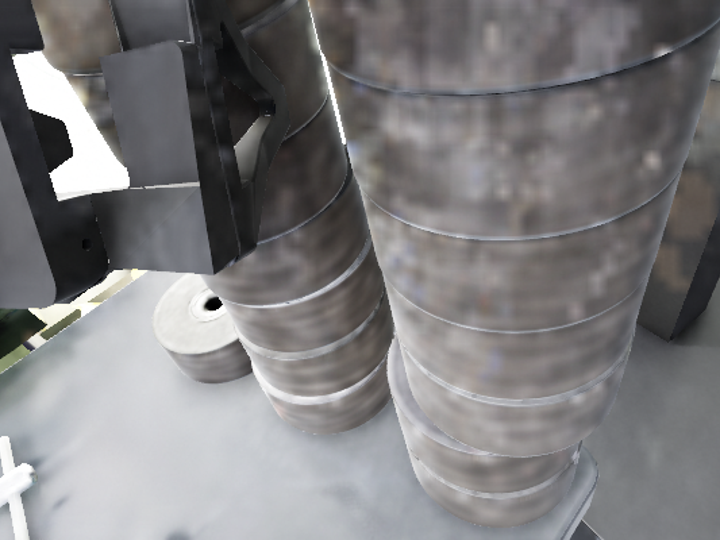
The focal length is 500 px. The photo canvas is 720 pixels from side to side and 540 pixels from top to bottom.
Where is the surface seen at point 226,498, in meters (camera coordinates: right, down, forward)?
(-0.083, 0.143, 0.310)

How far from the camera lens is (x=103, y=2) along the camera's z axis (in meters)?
0.15

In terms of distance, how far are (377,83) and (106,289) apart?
1475 mm

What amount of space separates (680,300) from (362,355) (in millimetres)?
501

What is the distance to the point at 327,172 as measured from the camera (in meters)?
0.22

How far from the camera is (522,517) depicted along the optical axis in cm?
25.8

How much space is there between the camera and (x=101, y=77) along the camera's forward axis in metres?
0.16

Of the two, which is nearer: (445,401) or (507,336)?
(507,336)

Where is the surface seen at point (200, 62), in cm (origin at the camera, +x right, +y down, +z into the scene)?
(-3.1, -4.0, 9.7)

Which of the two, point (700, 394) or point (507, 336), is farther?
point (700, 394)

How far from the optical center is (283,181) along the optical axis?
0.662 feet

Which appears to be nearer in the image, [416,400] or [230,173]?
[230,173]

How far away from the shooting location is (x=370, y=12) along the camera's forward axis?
0.10 metres

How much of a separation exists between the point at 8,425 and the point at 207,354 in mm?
182

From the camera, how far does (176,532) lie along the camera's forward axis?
30.2 cm

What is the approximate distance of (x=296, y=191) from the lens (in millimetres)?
208

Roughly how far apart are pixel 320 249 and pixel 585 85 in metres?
0.15
